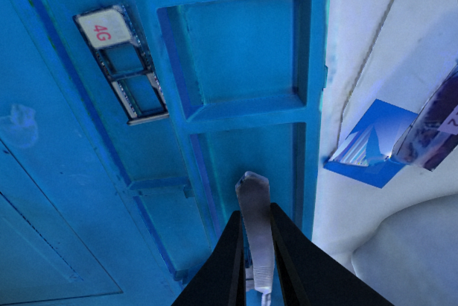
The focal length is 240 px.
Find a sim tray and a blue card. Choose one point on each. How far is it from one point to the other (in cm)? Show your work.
Sim tray: pixel (100, 29), depth: about 7.0 cm
Blue card: pixel (388, 122), depth: about 9.6 cm
Offset in the image plane: about 10.5 cm
Depth offset = 9.6 - 7.0 = 2.6 cm
Total distance = sqrt(offset in the image plane^2 + depth offset^2) = sqrt(10.5^2 + 2.6^2) = 10.8 cm
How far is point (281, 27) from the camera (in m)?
0.075
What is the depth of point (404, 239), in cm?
12.2
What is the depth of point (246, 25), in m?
0.074
